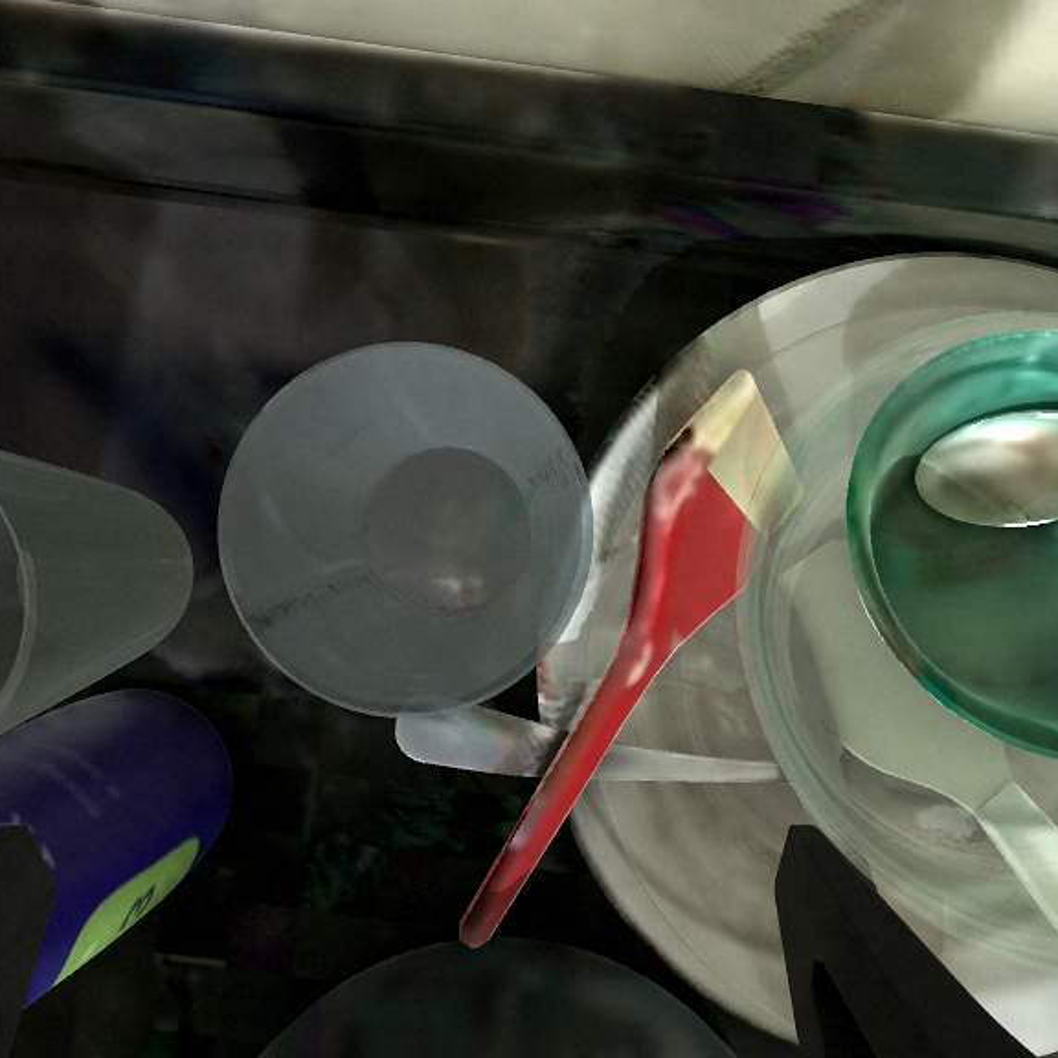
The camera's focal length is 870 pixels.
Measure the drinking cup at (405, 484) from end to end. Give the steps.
Physical size ~ 8.5 cm
Edge pixels: (405, 341), (405, 718)
Size in the image = 718 - 341 = 377 px
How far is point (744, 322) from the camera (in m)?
0.279
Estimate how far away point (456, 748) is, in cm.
25.4
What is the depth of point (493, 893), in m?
0.245
